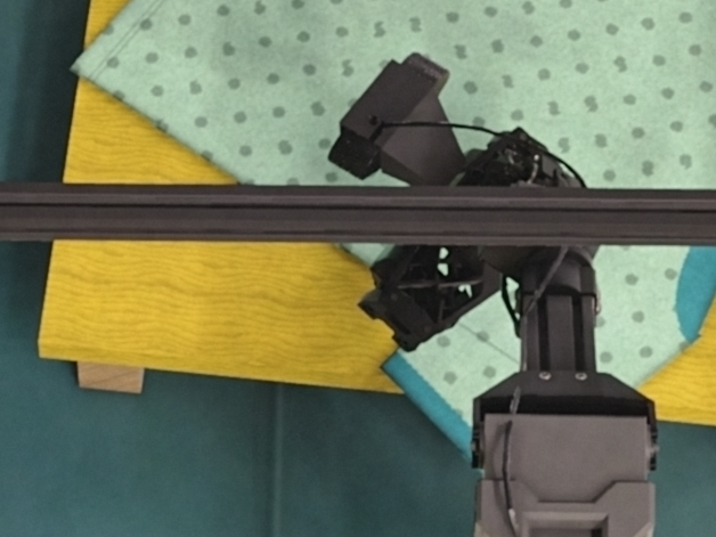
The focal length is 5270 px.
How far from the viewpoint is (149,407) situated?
3.423 metres

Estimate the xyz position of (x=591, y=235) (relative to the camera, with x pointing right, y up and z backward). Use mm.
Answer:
(105, 15, -2365)

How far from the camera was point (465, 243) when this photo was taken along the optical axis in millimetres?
2365

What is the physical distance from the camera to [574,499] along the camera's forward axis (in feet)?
9.385

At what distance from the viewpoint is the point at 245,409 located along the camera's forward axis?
342.3 centimetres

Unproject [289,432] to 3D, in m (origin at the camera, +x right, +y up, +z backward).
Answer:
(-0.045, -0.106, -3.416)

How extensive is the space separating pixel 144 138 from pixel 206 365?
0.548 ft

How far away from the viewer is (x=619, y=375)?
332.5 centimetres

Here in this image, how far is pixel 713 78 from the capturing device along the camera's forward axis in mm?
3432

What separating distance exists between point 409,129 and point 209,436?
0.322 metres

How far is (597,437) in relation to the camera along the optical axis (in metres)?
2.873

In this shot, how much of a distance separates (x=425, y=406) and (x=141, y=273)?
0.672 feet

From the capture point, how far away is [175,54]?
3436 mm

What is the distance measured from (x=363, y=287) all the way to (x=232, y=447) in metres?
0.143

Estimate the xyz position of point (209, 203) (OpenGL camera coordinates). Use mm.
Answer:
(-67, 29, -2360)

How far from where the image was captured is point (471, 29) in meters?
3.448
